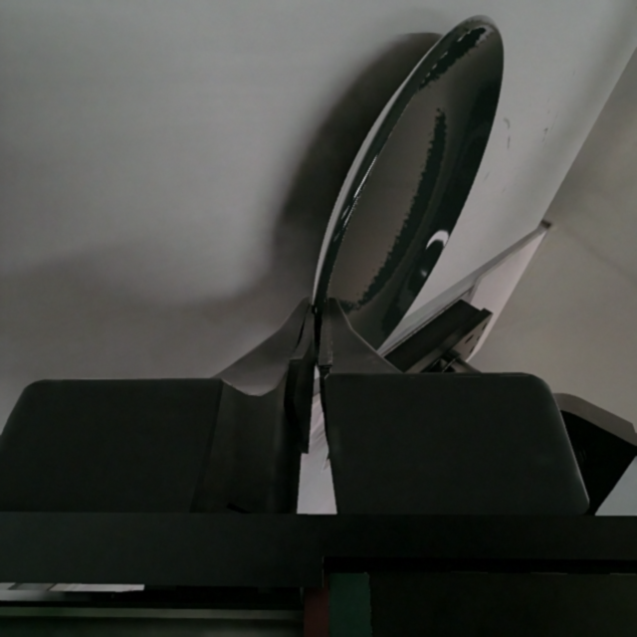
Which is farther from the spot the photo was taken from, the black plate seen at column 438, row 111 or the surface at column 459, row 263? It would be the surface at column 459, row 263.
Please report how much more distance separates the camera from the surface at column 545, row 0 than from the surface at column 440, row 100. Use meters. I'd say 0.032 metres.
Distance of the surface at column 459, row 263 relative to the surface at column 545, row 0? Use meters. Roughly 0.175 metres in a straight line.
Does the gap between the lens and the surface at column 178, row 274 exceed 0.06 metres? yes
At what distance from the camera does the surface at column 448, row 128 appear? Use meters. It's 0.187 metres away.
